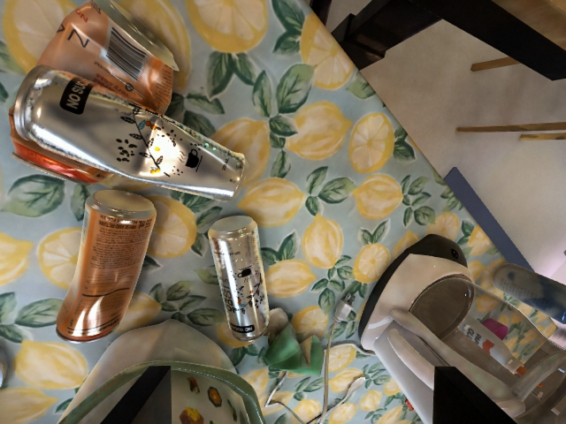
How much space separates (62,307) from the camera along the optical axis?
0.213m

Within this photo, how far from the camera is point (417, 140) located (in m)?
1.196

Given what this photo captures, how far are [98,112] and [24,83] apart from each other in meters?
0.035

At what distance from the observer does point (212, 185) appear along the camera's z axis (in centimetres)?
19.6

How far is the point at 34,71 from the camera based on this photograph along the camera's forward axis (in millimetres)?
131

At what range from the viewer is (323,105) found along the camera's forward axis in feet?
0.841

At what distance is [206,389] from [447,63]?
1.616 metres

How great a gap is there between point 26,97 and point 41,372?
0.340 metres

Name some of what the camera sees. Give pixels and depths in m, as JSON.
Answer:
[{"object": "spoon", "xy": [352, 389], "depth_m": 0.453}, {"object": "green cloth", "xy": [296, 362], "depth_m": 0.342}, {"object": "orange can", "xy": [104, 302], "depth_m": 0.208}, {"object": "silver can", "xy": [231, 238], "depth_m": 0.218}, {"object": "chair", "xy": [491, 129], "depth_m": 1.143}]

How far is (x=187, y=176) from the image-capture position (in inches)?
7.32

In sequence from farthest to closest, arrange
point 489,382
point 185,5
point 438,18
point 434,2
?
point 438,18 → point 434,2 → point 489,382 → point 185,5

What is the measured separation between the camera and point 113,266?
0.657 ft

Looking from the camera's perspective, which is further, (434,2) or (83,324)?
(434,2)

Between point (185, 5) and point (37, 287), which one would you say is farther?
point (37, 287)

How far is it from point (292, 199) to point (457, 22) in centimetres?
32.5

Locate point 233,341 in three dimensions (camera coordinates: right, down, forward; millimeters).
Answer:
(-78, 206, 332)

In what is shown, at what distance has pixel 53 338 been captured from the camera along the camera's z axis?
10.08 inches

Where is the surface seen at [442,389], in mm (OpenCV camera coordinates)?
(49, 54, 64)
